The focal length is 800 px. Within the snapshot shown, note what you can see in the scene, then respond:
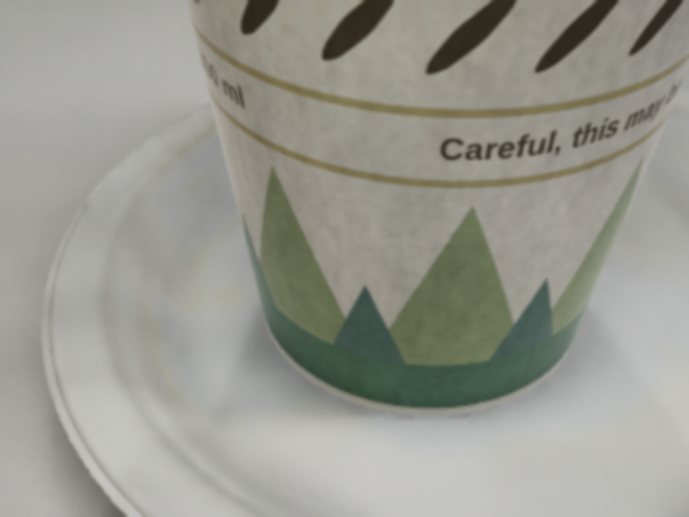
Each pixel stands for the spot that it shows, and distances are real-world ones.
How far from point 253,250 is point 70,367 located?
33 mm

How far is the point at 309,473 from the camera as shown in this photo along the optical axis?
12.2 cm

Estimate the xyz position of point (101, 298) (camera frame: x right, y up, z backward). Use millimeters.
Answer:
(-41, -7, -134)

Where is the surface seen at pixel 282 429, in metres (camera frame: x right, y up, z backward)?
(-0.010, -0.027, -0.128)

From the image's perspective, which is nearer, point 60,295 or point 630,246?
point 60,295

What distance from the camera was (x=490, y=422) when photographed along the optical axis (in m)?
0.128

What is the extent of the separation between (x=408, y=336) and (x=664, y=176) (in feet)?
0.302

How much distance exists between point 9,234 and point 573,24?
131mm

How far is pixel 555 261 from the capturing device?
10.8cm

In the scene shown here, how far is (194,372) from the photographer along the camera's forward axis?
5.39 inches

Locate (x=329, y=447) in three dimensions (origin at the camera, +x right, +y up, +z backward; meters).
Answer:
(-0.002, -0.030, -0.125)

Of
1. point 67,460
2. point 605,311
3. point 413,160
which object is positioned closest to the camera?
point 413,160

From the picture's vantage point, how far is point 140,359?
130 mm

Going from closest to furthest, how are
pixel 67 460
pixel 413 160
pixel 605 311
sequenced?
pixel 413 160, pixel 67 460, pixel 605 311

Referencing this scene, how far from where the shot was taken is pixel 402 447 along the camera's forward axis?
4.92 inches

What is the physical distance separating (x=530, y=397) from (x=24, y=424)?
0.272 feet

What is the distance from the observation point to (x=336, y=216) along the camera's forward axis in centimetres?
10.2

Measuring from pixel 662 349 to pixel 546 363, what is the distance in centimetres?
2.6

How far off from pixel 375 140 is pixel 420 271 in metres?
0.021

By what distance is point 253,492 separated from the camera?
0.111 m

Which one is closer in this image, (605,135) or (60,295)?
(605,135)

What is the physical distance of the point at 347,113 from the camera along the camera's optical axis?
9.0 centimetres

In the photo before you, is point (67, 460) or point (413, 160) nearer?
point (413, 160)
